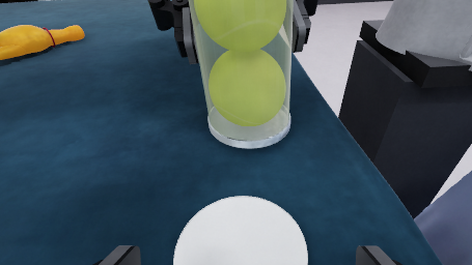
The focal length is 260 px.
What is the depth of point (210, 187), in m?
0.183
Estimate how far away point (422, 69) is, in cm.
28.9
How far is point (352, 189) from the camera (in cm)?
18.1
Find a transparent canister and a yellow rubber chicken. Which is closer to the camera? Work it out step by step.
Transparent canister: at (245, 74), depth ≈ 17.7 cm
Yellow rubber chicken: at (6, 46), depth ≈ 34.2 cm
Depths: 17.7 < 34.2
Answer: transparent canister
